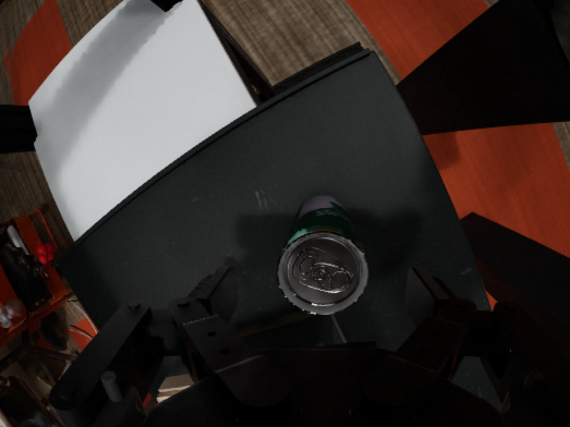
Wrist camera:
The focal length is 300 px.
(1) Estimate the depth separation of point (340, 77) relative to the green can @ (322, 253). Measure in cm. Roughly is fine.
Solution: around 10 centimeters
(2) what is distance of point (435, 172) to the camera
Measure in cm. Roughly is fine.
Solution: around 27 centimeters
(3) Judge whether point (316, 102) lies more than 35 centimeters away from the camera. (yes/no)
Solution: no
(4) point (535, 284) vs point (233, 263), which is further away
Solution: point (535, 284)
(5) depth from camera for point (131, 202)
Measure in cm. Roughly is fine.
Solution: around 31 centimeters
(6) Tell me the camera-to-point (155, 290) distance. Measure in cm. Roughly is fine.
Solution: around 33 centimeters
